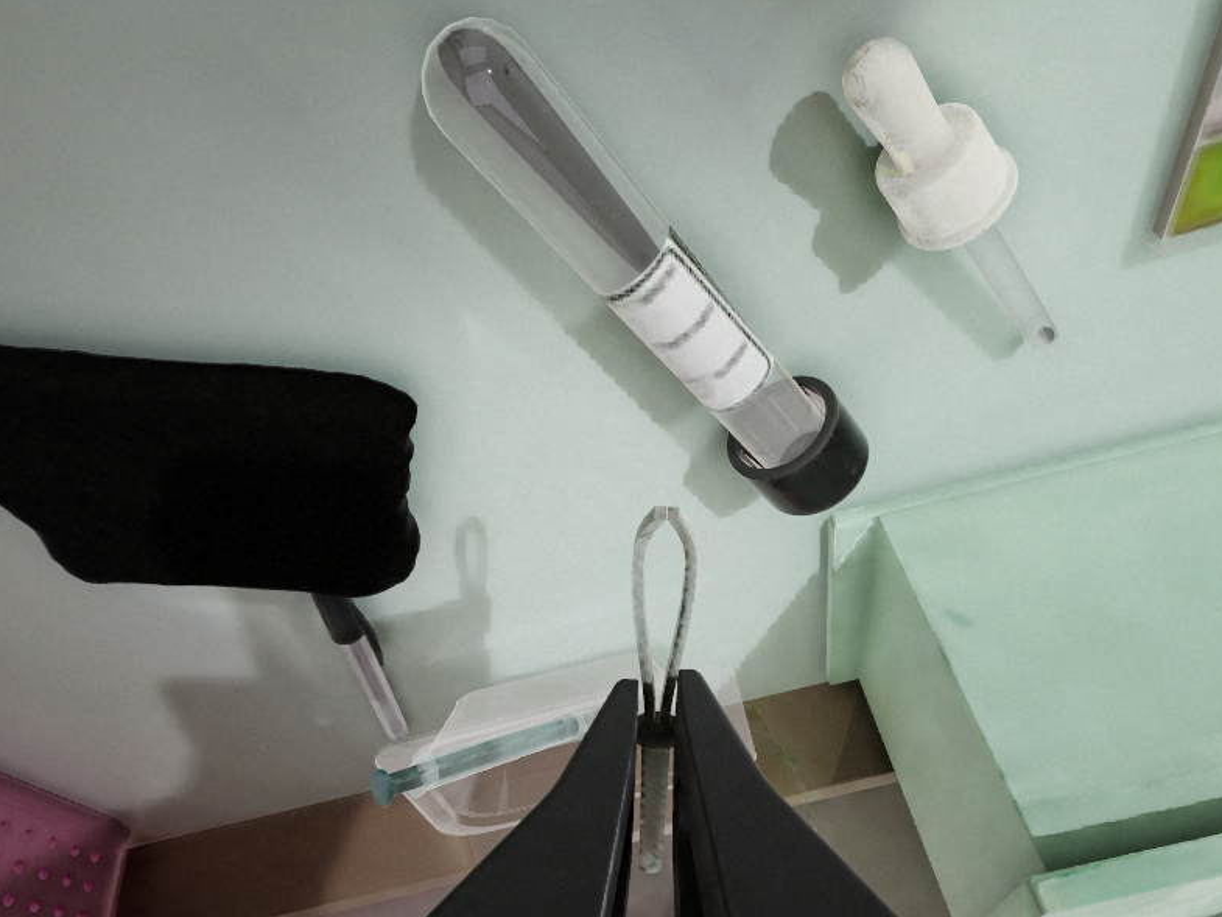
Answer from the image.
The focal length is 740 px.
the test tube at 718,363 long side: 0.113 metres
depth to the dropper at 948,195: 0.136 metres
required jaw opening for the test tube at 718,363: 0.019 metres
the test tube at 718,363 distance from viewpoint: 0.158 metres
